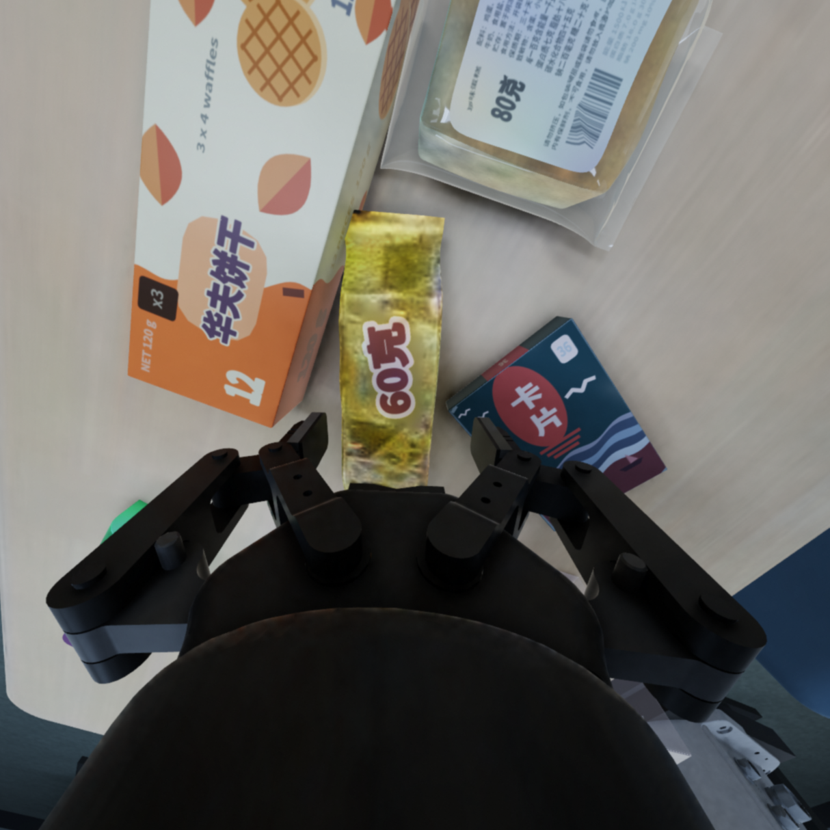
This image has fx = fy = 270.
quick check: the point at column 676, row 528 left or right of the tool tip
That's right.
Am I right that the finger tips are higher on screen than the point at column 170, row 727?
Yes.
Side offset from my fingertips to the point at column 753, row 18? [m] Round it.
Roughly 0.17 metres right.
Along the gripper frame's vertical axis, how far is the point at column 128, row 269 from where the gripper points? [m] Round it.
You'd move 0.09 metres up.
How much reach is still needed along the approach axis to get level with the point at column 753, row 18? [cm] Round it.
Roughly 6 centimetres.
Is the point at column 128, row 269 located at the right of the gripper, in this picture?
no
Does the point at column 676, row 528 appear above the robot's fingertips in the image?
No.
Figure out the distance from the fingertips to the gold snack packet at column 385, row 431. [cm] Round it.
Close to 2 centimetres.
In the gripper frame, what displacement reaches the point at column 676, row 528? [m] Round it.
The gripper should go 0.25 metres right, 0.12 metres down and 0.06 metres forward.
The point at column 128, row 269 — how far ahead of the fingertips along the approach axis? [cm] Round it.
Around 6 centimetres to go.
